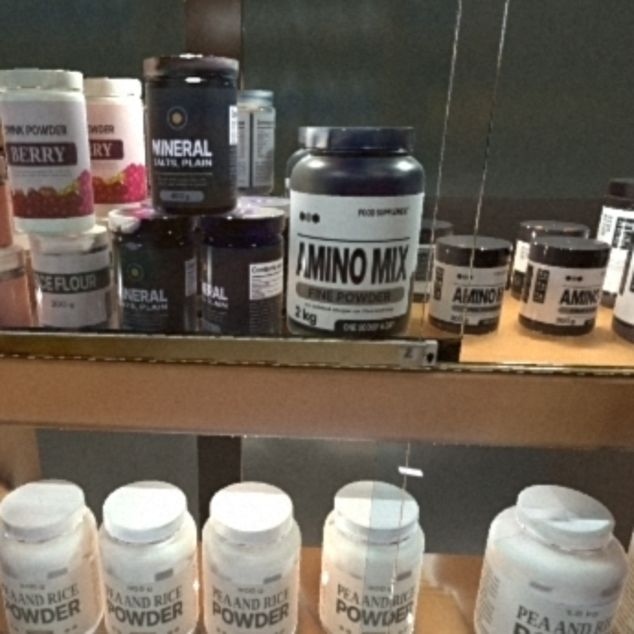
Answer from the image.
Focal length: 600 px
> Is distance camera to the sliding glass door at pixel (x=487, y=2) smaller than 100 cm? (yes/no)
Yes
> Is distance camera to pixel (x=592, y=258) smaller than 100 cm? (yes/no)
Yes
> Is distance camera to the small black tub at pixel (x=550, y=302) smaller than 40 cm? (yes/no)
No
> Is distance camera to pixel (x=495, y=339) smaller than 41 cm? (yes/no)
No
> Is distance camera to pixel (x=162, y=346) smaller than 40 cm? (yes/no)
No
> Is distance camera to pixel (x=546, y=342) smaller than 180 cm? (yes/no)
Yes
